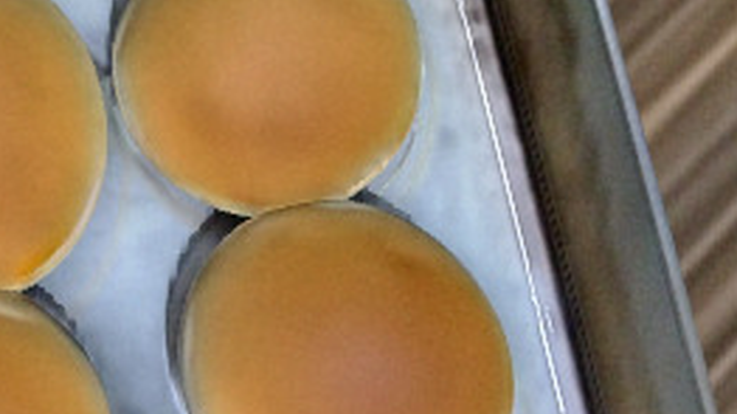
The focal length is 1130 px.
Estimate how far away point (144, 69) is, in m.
0.37
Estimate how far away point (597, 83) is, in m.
0.36
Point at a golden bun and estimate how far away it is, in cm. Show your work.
Position in the image: (260, 7)
Endpoints: (115, 88), (418, 33)
Span in pixels = √((418 − 115)² + (88 − 33)²) = 308 px
Physical span ≈ 10.6 cm
Depth = focal length × physical span / span in pixels = 1130 × 10.6 / 308 = 38.9 cm
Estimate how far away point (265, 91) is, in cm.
36.7
